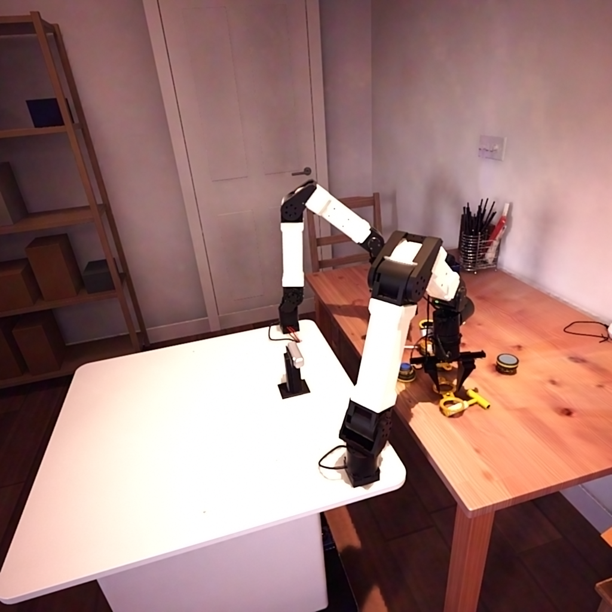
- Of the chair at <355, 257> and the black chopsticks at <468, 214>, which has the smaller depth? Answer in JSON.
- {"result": "black chopsticks"}
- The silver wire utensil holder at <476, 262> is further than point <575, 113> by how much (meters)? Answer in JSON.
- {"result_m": 0.37}
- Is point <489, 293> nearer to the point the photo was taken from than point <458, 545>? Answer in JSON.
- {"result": false}
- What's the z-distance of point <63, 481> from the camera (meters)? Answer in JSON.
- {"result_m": 0.86}
